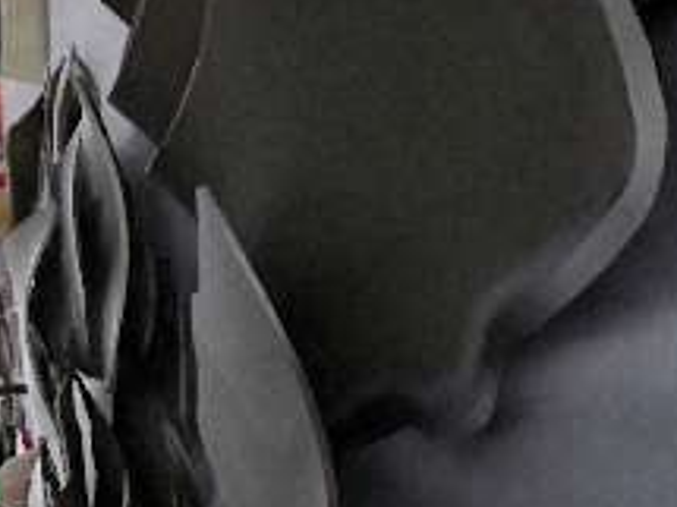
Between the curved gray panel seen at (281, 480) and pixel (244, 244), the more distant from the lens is pixel (244, 244).
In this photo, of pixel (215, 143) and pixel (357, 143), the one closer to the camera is pixel (357, 143).
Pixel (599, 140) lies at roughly 8.2 cm from the camera.
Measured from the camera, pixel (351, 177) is 13.7 cm away.
